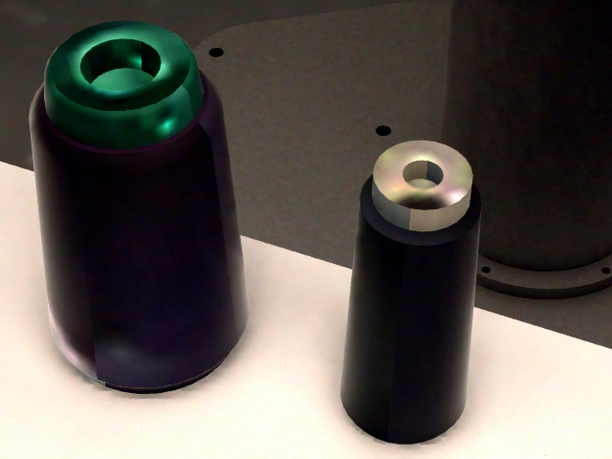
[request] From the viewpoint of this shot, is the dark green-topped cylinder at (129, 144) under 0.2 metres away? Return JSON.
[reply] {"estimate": false}
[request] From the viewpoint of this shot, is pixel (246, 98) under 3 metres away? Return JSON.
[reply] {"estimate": true}
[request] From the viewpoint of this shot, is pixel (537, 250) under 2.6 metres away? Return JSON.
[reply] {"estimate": true}
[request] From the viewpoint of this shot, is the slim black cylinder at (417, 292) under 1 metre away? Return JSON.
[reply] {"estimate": true}
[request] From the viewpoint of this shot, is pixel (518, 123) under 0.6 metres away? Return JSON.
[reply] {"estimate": false}
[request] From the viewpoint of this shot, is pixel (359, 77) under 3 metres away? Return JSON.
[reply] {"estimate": true}
